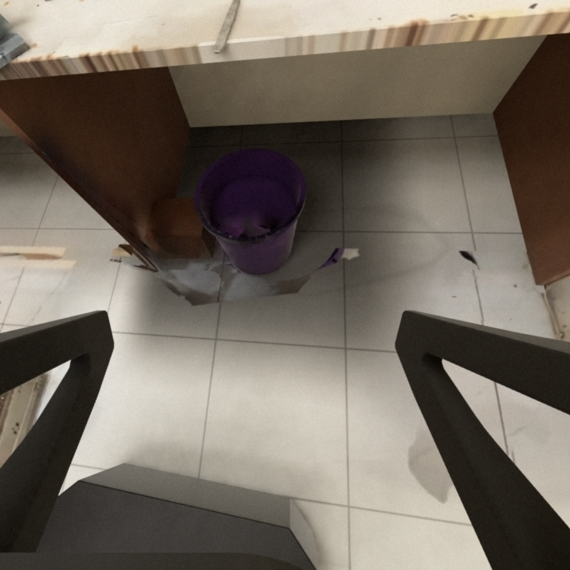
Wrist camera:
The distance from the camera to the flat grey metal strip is 356 millimeters.
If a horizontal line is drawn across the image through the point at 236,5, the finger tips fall below it.
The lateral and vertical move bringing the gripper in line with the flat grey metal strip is 26 millimeters left and 174 millimeters up.
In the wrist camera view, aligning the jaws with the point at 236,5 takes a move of 13 millimeters left and 204 millimeters up.
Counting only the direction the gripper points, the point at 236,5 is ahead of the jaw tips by 396 millimeters.
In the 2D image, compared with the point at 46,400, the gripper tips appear higher.
